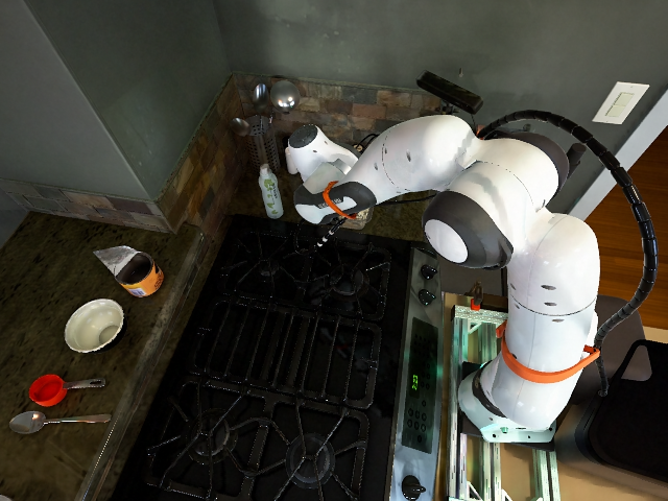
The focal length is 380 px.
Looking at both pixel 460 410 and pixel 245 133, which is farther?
pixel 245 133

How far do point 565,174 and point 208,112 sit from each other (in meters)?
0.878

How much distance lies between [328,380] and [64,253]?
71.7cm

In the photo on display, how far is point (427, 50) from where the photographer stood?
97.3 cm

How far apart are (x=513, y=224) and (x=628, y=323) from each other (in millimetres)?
610

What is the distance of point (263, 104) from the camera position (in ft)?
3.791

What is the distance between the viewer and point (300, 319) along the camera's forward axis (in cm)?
100.3

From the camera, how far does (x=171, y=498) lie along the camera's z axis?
788 millimetres

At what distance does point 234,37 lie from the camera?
3.423 ft

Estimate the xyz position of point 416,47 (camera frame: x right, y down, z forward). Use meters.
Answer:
(0.213, -0.521, 0.972)

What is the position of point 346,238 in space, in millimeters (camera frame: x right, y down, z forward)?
(36, -36, 1146)

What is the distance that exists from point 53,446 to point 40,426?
50 mm

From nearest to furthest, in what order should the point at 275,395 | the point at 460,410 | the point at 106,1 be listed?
the point at 106,1 < the point at 275,395 < the point at 460,410

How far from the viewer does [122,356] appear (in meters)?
0.784

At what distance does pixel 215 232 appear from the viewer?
1.167 metres

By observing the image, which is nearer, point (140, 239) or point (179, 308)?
point (140, 239)

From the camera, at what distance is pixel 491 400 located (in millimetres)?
792
